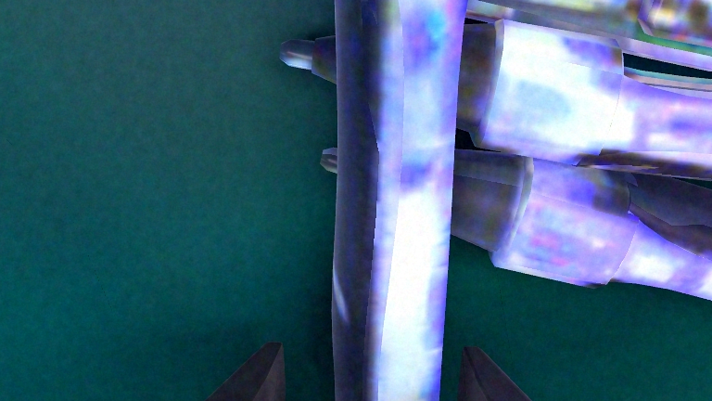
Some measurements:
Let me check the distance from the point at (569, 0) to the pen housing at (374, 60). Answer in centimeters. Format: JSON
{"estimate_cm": 4.3}
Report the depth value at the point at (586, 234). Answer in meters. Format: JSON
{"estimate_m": 0.098}
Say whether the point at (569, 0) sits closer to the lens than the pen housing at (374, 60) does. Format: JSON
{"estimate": false}
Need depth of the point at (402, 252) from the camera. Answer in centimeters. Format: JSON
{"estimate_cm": 8.6}
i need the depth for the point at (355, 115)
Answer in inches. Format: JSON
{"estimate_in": 3.2}
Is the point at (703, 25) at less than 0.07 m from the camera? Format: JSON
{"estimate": false}
